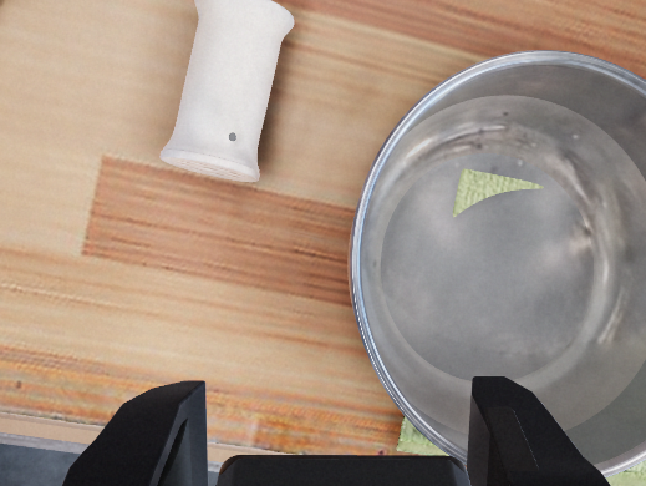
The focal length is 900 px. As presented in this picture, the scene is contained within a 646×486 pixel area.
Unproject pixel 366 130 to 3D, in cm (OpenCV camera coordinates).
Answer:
(1.4, -3.7, 29.4)

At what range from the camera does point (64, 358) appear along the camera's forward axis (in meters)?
0.272

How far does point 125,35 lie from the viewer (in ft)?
0.912

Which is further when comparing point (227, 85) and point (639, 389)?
point (639, 389)

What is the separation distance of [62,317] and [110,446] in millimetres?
137

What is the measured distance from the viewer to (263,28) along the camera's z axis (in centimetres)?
26.1

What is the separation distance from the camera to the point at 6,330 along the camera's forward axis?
0.268 metres

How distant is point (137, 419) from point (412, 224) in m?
0.156

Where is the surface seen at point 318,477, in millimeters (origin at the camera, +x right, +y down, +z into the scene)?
(-1, 26, 98)

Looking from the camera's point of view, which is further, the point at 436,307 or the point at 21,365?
the point at 436,307

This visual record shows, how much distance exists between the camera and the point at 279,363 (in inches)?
11.25

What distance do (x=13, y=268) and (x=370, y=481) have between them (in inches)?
7.82

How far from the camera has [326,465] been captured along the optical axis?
3.93 inches

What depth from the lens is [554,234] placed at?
301 mm

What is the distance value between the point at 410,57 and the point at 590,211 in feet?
0.262

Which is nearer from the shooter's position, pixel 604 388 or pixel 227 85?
pixel 227 85

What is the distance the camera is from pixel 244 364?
283mm

